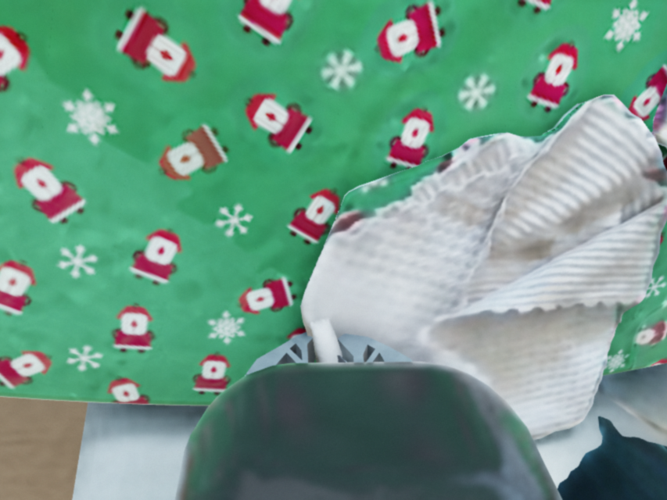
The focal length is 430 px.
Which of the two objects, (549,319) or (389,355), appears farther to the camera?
(549,319)

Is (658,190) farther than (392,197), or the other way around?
(658,190)

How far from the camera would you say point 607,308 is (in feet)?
0.669

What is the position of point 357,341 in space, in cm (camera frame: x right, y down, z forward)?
(0.9, 3.5, 16.6)

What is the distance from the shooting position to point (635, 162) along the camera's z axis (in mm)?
170

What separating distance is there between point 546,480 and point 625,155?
0.175m

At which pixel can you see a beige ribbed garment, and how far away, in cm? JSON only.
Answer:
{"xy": [537, 276], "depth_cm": 18.5}

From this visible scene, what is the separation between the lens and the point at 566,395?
228 millimetres

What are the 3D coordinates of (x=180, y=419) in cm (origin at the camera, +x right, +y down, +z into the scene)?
(-7.5, 8.2, 20.7)

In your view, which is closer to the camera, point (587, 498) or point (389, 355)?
point (389, 355)

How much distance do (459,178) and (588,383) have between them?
146mm

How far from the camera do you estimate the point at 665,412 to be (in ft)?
0.894

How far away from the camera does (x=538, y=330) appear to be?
200mm

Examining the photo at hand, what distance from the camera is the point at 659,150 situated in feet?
0.565

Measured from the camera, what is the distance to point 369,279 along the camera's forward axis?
16.8cm

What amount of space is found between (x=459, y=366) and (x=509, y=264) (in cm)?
5.4

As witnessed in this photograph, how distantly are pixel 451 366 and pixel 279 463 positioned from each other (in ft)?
0.602

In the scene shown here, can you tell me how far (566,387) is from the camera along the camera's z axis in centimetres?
22.5
